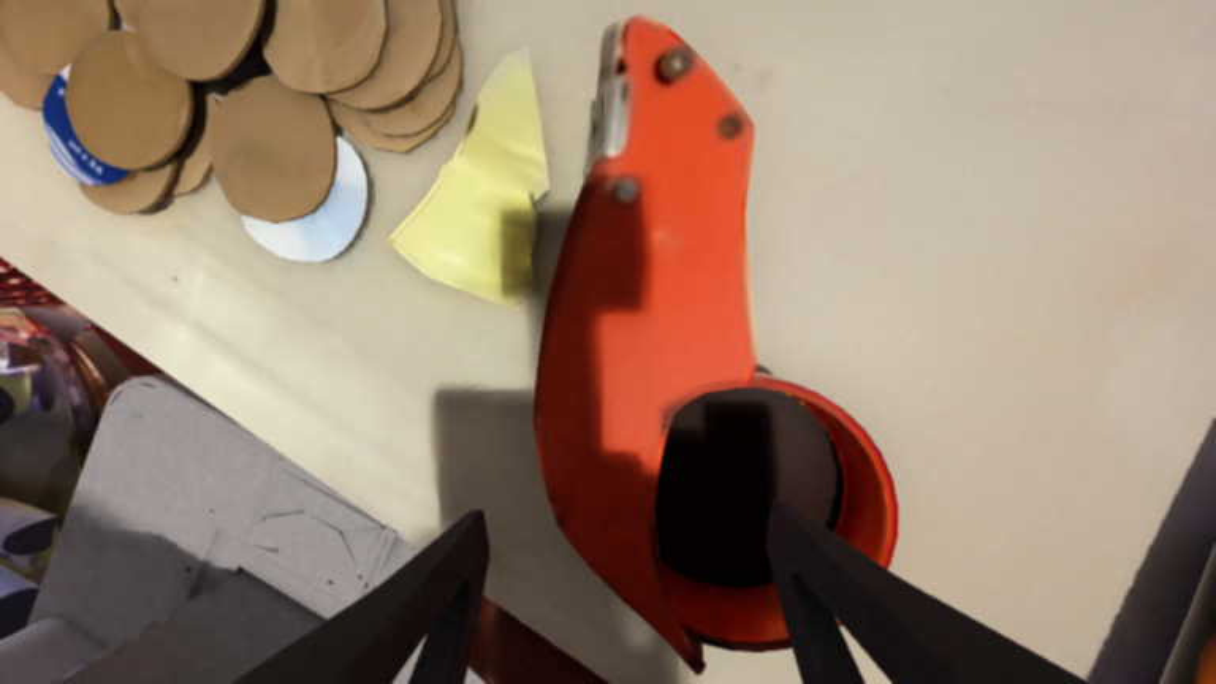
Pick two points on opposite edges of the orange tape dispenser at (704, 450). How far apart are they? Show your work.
Real size ~ 14.1 cm
Endpoints: (589, 155), (782, 649)
Size in pixels = sqrt((782 - 589)**2 + (649 - 155)**2) = 530 px
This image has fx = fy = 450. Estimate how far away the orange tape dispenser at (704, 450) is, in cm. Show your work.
Distance = focal length * real size / size in pixels = 450 * 14.1 / 530 = 12.0 cm
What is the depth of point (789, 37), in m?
0.158
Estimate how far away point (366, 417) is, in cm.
18.8
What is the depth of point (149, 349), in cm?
20.0
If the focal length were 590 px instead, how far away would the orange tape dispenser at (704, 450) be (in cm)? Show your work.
Distance = focal length * real size / size in pixels = 590 * 14.1 / 530 = 15.7 cm
